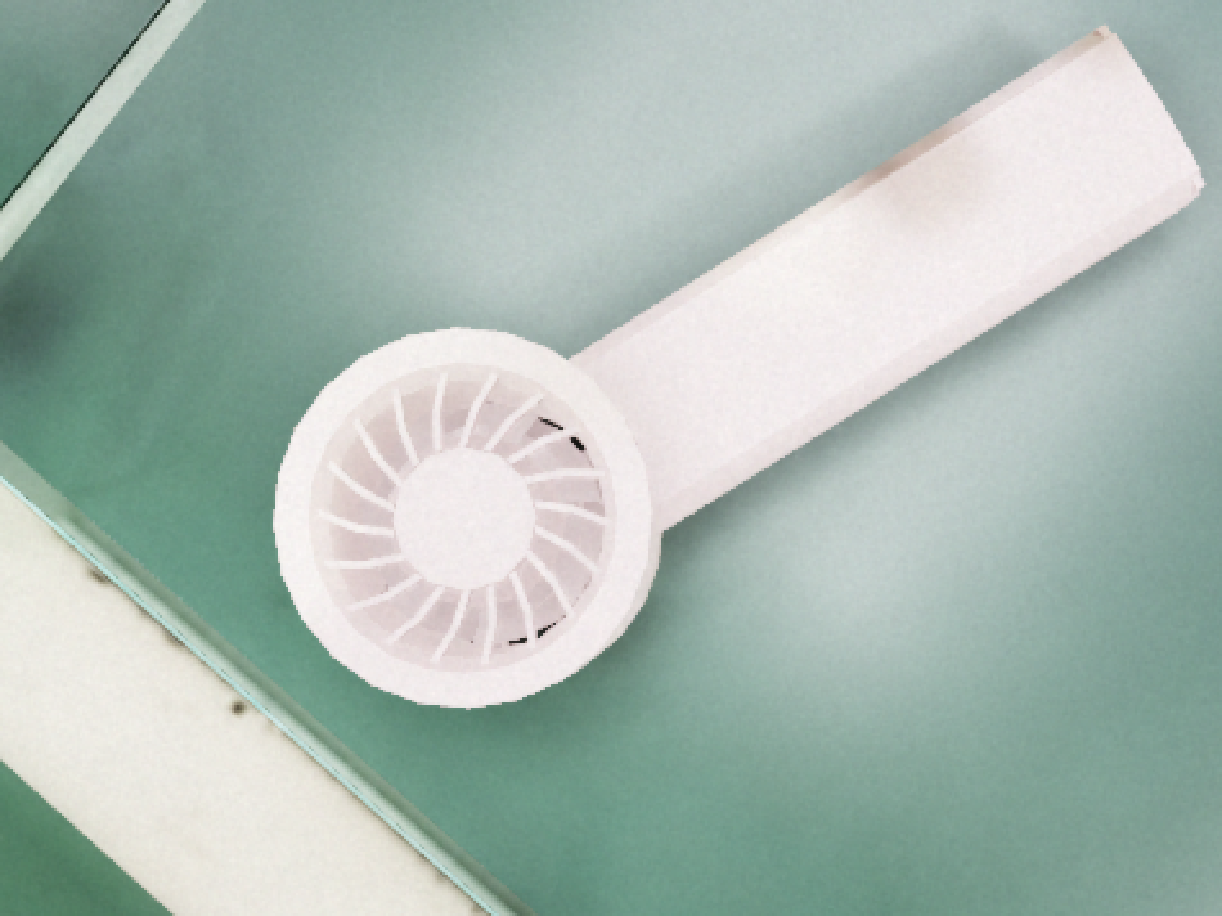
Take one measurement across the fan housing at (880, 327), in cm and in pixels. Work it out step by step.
True size ≈ 16.8 cm
Edge pixels: (291, 596), (1203, 181)
Size in pixels = sqrt((1203 - 291)^2 + (596 - 181)^2) = 1002 px
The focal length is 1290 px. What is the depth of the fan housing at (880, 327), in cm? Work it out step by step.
Depth = focal length * true size / size in pixels = 1290 * 16.8 / 1002 = 21.6 cm
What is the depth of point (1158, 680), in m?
0.246
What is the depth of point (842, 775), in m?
0.251
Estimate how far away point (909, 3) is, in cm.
24.4
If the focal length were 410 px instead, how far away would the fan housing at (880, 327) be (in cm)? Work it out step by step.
Depth = focal length * true size / size in pixels = 410 * 16.8 / 1002 = 6.9 cm
